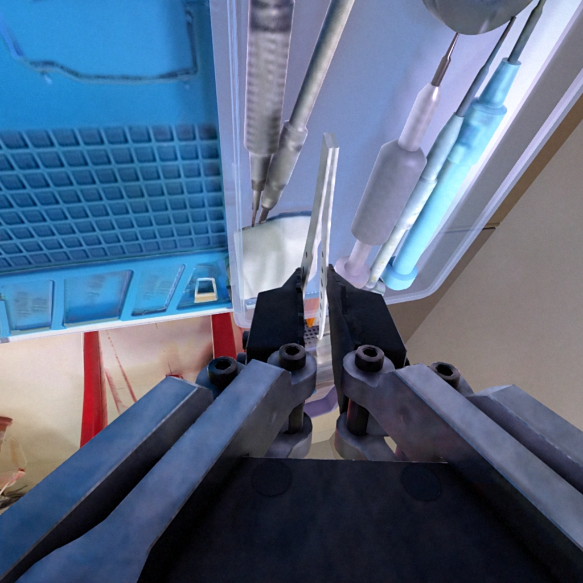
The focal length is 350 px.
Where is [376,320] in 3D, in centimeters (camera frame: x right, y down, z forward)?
(2.1, 0.7, 8.4)

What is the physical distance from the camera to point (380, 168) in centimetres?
13.0

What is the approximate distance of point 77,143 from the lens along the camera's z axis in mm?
122

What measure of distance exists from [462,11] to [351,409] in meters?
0.109

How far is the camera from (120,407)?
1279 millimetres

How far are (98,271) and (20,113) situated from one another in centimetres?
7.4

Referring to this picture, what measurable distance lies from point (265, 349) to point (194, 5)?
101mm

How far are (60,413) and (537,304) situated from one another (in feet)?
4.892

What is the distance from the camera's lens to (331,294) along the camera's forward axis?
4.37 inches

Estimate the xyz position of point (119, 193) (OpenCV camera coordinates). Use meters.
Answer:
(-0.070, -0.040, 0.141)

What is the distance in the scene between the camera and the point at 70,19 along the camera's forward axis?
0.096 meters

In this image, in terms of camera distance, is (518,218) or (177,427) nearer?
(177,427)

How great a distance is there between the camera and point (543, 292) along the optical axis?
82.5 cm

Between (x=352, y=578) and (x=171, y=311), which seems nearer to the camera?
(x=352, y=578)

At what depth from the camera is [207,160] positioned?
139 millimetres

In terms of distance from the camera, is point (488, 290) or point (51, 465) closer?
point (488, 290)

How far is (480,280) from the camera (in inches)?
39.69
